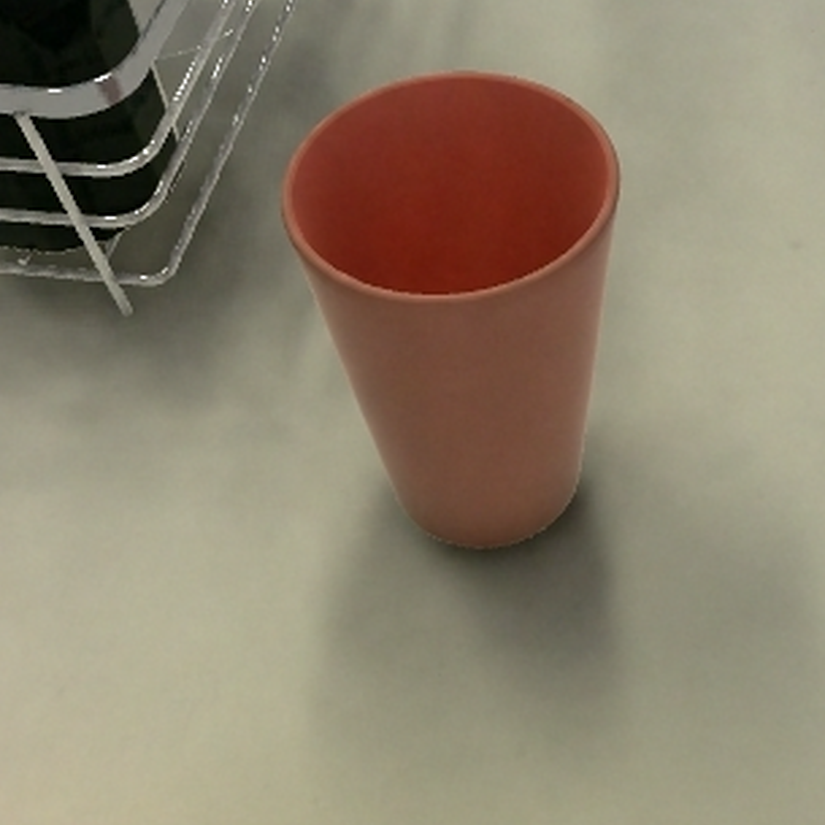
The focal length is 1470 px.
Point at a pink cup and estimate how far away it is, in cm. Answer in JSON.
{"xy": [501, 307], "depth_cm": 35.7}
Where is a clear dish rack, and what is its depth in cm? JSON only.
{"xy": [158, 31], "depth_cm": 45.5}
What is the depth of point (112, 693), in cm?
43.2
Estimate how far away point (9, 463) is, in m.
0.49
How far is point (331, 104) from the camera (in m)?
0.61
